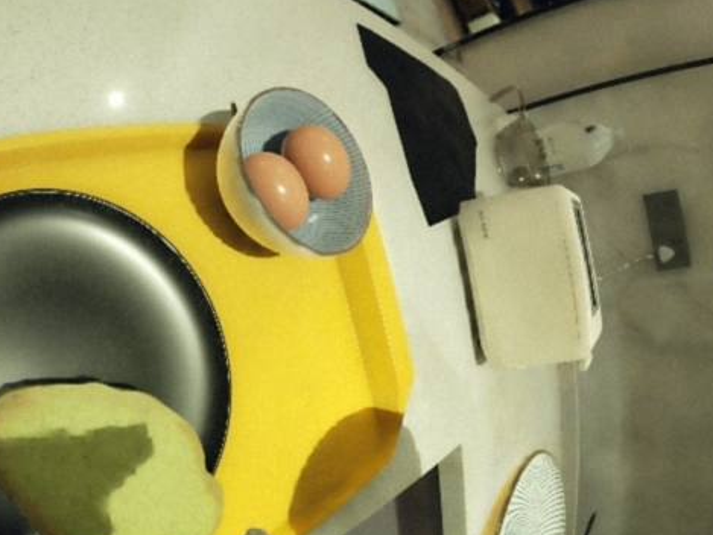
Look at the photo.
sensor-to-green bread slice at (158,490) distance: 0.168 m
Euclidean distance the toaster at (525,256) to the spot at (636,449): 0.730 m
camera range to the glass jug at (520,157): 0.732 m
camera range to the toaster at (525,256): 0.496 m
